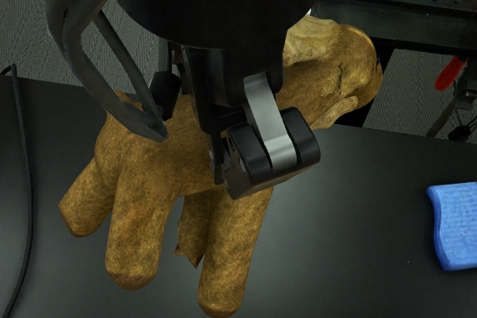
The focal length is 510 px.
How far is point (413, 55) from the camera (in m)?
1.652
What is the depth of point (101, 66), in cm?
165.1
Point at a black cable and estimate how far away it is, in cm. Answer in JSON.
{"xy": [17, 96], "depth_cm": 74.0}
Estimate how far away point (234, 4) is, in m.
0.140
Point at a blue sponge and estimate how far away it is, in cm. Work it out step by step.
Position in the image: (456, 219)
Endpoints: (455, 183), (469, 268)
Size in pixels = sqrt((469 - 455)^2 + (268 - 183)^2) = 86 px
True size: about 11.1 cm
Depth = focal length * true size / size in pixels = 510 * 11.1 / 86 = 65.8 cm
